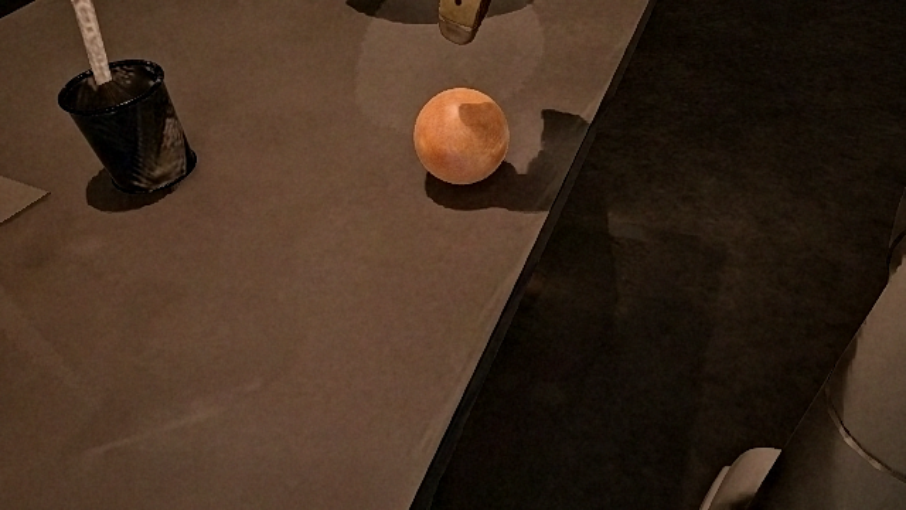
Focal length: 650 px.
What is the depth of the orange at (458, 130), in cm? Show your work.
Physical span ≈ 8.2 cm
Edges: (440, 93), (482, 178)
Span in the image = √((482 − 440)² + (178 − 93)²) = 95 px
Distance = focal length × physical span ÷ span in the image = 650 × 8.2 ÷ 95 = 56.1 cm
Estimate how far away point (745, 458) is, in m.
1.022
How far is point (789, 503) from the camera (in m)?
0.708
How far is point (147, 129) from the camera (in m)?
0.603
